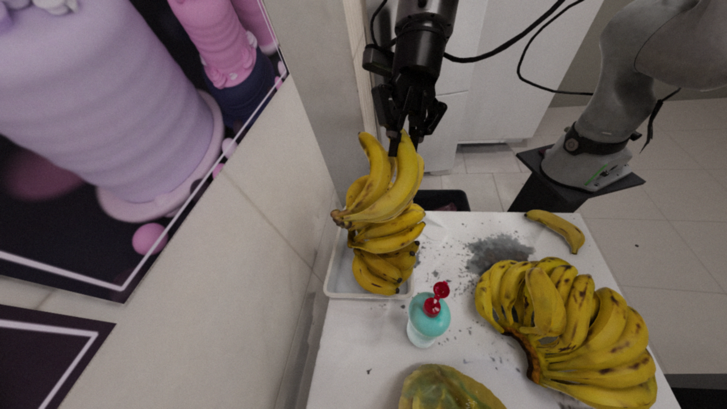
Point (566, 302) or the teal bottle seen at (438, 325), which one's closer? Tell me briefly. The teal bottle seen at (438, 325), by the look of it.
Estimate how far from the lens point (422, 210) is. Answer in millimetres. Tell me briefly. It's 545mm away.
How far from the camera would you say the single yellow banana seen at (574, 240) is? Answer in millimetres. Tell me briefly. 548mm or so.
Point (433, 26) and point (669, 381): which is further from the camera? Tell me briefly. Probably point (669, 381).
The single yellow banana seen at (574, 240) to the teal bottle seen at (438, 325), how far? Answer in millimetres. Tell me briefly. About 480mm.
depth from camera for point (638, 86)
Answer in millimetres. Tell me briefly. Around 481mm.
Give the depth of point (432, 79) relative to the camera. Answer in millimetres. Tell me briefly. 353mm, roughly.
